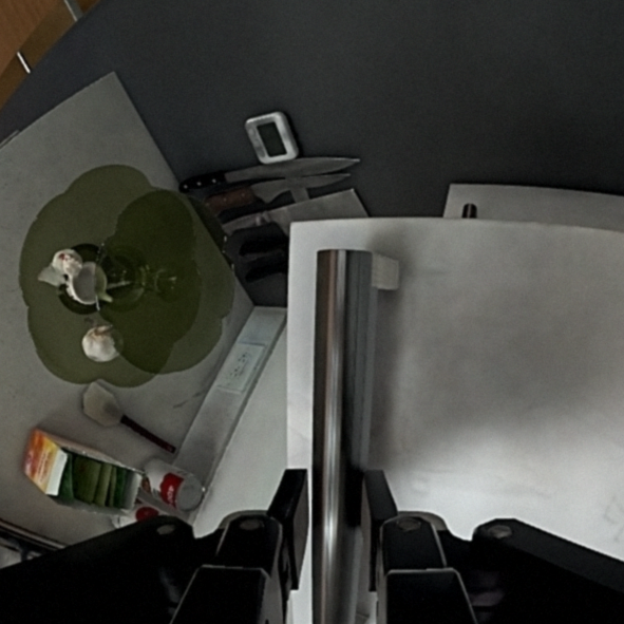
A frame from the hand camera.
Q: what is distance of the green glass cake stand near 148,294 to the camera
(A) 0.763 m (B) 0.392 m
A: B
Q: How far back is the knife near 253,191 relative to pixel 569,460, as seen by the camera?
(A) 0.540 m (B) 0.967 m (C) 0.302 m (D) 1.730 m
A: A
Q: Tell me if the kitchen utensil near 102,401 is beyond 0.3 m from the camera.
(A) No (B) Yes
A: B
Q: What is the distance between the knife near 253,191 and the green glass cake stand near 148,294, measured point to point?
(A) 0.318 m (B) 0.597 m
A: A
